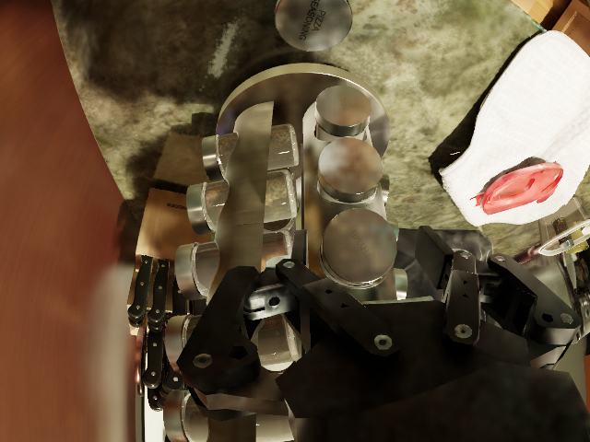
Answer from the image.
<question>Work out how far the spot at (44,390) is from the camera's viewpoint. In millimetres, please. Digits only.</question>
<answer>173</answer>
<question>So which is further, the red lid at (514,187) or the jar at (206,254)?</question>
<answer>red lid</answer>
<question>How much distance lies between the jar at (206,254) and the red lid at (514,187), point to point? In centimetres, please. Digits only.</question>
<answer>49.7</answer>
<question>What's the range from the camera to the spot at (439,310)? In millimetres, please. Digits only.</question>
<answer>87</answer>
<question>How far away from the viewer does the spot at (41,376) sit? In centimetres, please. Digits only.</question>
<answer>17.6</answer>
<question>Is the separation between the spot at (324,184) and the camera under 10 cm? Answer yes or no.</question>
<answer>no</answer>
